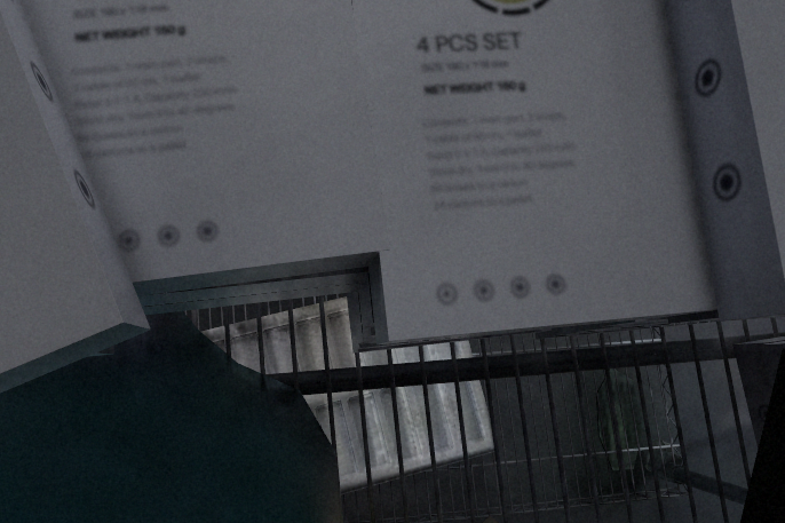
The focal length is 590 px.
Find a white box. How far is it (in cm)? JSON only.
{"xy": [500, 77], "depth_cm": 20.1}
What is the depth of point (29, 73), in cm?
16.1
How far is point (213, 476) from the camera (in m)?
0.337
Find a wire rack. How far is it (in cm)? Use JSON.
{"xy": [404, 374], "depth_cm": 36.1}
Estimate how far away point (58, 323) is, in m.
0.148
